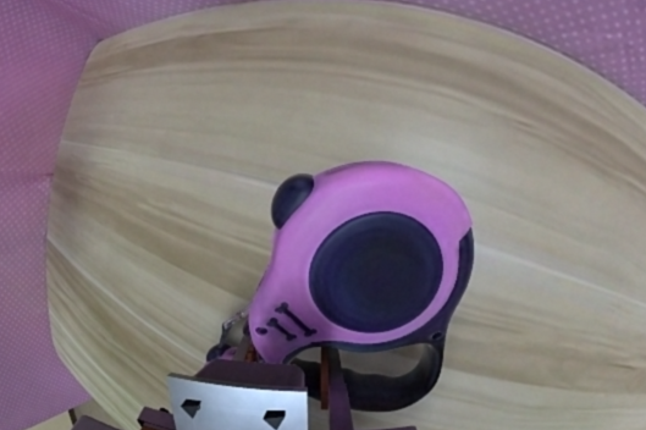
How far sideways must you move the gripper to be aligned with pixel (556, 277)? [cm] -> 18.8 centimeters to the right
Looking down the gripper's axis, how far ahead of the tips is pixel (397, 368)? [cm] -> 3.1 centimeters
I need to point straight at pixel (597, 105). How much left/right, how much up/down? [cm] -> 24.7 centimeters to the right, 15.6 centimeters up
side-to-side offset of pixel (397, 368) from fingertips
[cm] -> 7.1 centimeters to the right
Let me know the depth of pixel (556, 277). [cm] -> 15.0 centimeters
How far past the fingertips, in the pointing direction, is pixel (597, 105)? [cm] -> 4.8 centimeters
In camera terms, does the TCP go up or down to point at pixel (556, 277)? -> Up
